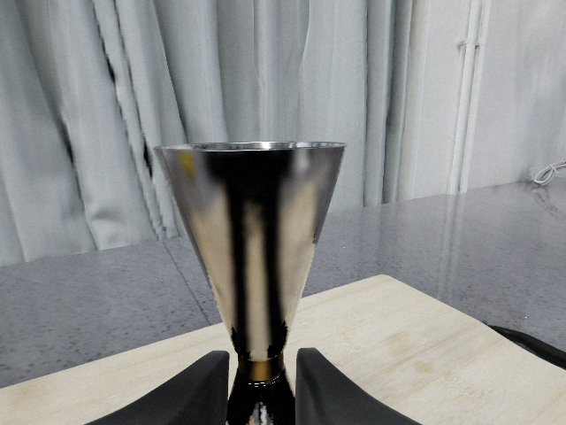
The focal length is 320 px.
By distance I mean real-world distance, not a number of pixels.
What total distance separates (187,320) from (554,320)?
31.2 centimetres

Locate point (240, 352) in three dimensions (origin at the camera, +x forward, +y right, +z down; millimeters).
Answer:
(87, -12, 38)

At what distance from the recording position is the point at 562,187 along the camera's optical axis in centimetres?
85.4

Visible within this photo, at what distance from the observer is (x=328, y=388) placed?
64 millimetres

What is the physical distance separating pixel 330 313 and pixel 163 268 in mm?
224

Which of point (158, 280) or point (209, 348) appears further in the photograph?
point (158, 280)

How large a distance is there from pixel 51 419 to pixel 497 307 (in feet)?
1.103

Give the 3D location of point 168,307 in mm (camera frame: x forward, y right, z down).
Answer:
(296, -107, 88)

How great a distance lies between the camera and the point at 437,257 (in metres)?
0.403

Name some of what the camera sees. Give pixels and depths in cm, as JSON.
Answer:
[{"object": "silver metal jigger", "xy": [239, 222], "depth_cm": 6.5}]

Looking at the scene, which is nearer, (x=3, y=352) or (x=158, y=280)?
(x=3, y=352)

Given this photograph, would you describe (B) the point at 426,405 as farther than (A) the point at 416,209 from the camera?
No

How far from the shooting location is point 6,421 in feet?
0.521

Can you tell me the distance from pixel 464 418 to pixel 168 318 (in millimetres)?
226

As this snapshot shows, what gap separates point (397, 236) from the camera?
0.481 m

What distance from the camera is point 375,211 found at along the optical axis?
0.634m

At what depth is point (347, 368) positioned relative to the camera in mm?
191

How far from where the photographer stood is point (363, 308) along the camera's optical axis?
25.4cm
